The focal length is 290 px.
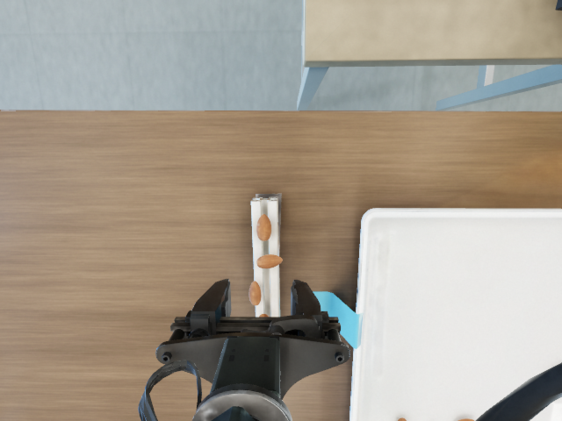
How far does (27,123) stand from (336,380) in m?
0.343

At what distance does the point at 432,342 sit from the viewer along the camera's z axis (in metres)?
0.258

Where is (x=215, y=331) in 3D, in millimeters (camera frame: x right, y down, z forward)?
(-38, 71, 169)

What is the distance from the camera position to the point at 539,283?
0.244m

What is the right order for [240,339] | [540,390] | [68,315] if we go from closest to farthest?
[540,390]
[240,339]
[68,315]

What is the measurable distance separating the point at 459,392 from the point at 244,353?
0.812 ft

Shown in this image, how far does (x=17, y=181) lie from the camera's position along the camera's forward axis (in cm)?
23.7

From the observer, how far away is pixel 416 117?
221mm

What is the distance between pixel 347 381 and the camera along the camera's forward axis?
272 mm

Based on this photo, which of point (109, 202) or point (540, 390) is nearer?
point (540, 390)

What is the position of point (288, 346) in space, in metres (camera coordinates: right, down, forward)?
(0.004, 0.072, 0.152)

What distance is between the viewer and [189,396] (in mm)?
279

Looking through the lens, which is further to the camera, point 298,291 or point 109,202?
point 109,202

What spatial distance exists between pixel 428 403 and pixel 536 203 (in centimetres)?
20.3

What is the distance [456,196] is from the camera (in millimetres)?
233

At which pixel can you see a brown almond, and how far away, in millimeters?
(263, 222), 211 millimeters

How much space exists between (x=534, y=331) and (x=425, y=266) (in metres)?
0.118

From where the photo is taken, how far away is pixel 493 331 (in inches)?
10.03
